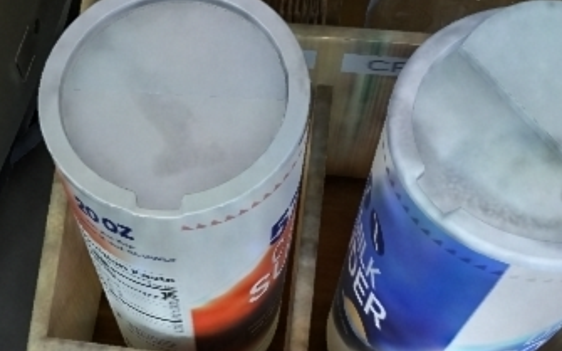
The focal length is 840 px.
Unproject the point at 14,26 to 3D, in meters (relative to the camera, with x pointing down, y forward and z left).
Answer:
(-0.068, 0.375, 0.120)

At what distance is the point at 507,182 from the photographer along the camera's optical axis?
8.86 inches

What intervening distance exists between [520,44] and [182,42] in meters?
0.09

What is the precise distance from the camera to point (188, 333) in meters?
0.31

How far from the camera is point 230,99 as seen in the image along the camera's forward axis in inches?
9.41

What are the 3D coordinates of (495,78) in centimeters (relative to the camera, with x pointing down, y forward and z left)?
(-2.5, 23.7, -5.5)

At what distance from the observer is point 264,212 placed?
24.1 cm

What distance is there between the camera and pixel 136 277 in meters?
0.27

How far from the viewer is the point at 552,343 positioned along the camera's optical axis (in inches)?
13.20

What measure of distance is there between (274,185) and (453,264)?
5.1 centimetres

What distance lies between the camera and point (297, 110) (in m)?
0.23

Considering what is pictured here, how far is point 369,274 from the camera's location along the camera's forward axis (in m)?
0.28

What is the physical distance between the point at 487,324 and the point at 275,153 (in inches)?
3.21

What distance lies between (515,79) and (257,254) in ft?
0.29

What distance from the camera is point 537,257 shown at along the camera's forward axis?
21.2 cm

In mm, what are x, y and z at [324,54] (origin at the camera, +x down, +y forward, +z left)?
(-47, 348, -16)
